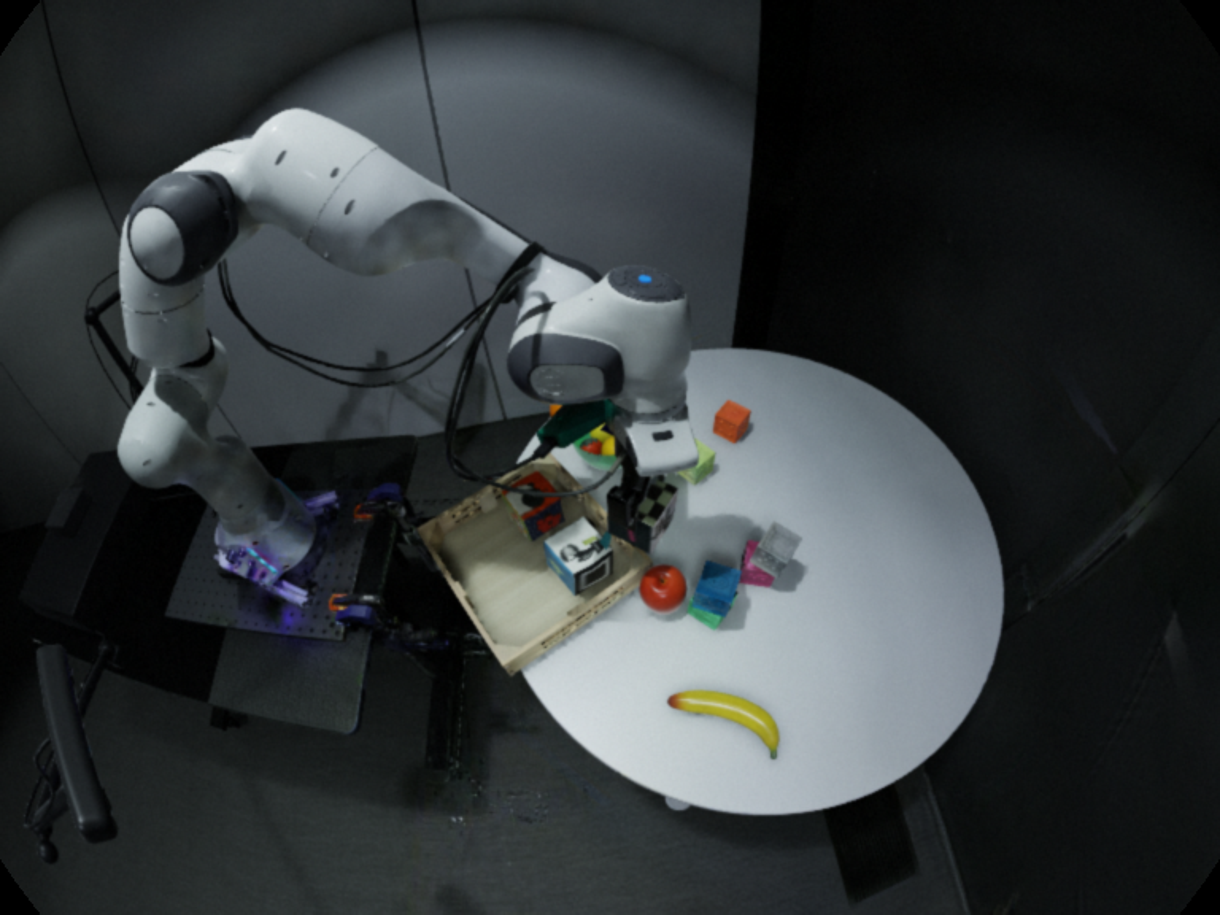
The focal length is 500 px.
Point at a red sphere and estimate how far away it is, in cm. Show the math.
Pixel: (656, 596)
Endpoints: (645, 571), (680, 606)
Size in pixels = sqrt((680 - 645)^2 + (606 - 571)^2) = 49 px
Physical size ≈ 7.6 cm
Depth = focal length * physical size / size in pixels = 500 * 7.6 / 49 = 77.6 cm
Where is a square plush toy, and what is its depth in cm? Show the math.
Pixel: (579, 542)
Endpoints: (565, 526), (598, 582)
Size in pixels = sqrt((598 - 565)^2 + (582 - 526)^2) = 65 px
Physical size ≈ 10.3 cm
Depth = focal length * physical size / size in pixels = 500 * 10.3 / 65 = 79.2 cm
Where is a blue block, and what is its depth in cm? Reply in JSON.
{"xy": [714, 598], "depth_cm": 67.2}
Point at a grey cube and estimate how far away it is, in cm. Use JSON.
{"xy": [782, 548], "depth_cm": 71.6}
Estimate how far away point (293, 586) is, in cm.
71.5
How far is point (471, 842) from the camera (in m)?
1.074
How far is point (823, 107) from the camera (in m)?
1.156
